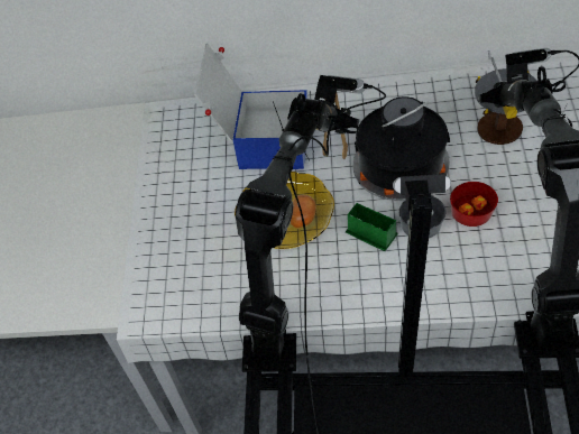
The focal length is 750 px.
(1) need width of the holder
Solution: 8 cm
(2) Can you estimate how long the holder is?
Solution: 13 cm
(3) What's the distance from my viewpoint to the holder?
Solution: 181 cm
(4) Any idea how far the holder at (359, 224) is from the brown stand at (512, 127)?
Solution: 51 cm
